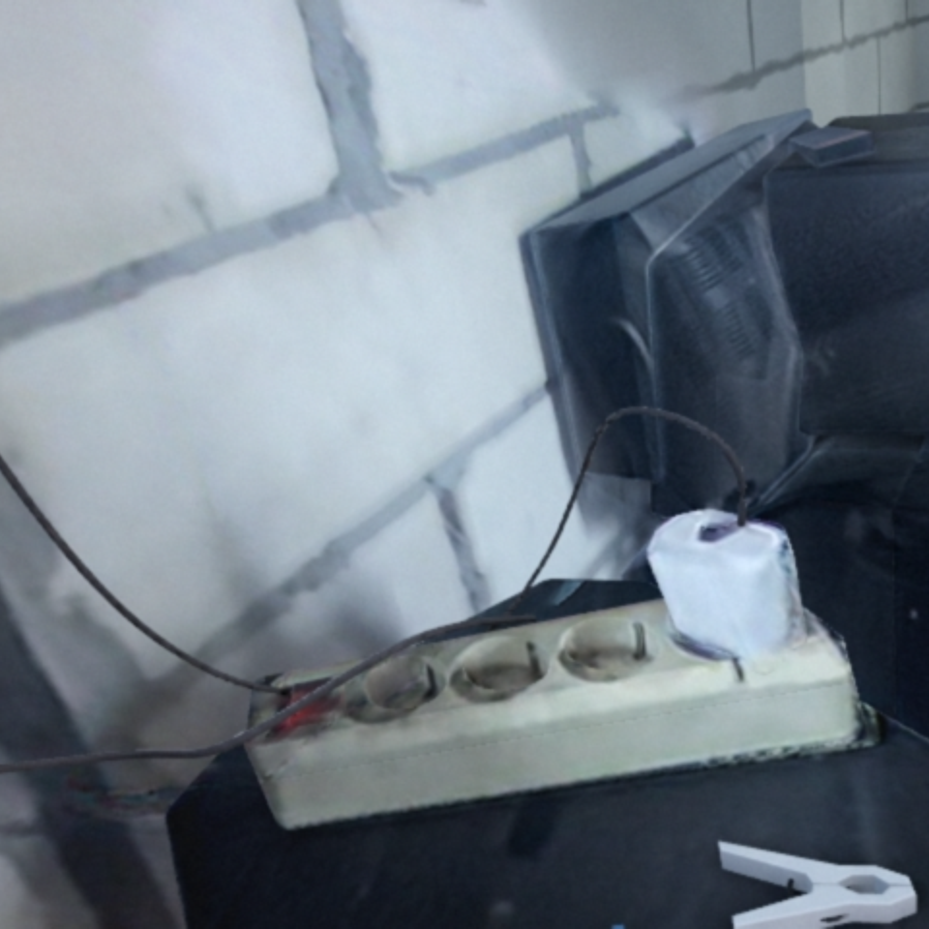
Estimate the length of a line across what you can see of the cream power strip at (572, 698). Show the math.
True size: about 23.0 cm
Opposite edges: (245, 750), (847, 656)
Apparent size = sqrt((847 - 245)^2 + (750 - 656)^2) = 609 px
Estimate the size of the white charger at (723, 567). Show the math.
True size: about 6.2 cm
Opposite edges: (704, 509), (759, 673)
Apparent size = sqrt((759 - 704)^2 + (673 - 509)^2) = 173 px
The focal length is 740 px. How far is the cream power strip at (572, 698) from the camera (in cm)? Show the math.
Distance from the camera = focal length * true size / apparent size = 740 * 23.0 / 609 = 27.9 cm
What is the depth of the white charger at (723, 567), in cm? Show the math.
Distance from the camera = focal length * true size / apparent size = 740 * 6.2 / 173 = 26.5 cm
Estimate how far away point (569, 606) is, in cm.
40.8
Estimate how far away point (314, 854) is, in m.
0.305
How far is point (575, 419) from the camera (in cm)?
75.8
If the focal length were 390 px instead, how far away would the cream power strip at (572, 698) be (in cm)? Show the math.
Distance from the camera = focal length * true size / apparent size = 390 * 23.0 / 609 = 14.7 cm
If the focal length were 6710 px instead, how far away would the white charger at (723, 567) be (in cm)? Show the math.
Distance from the camera = focal length * true size / apparent size = 6710 * 6.2 / 173 = 240.5 cm
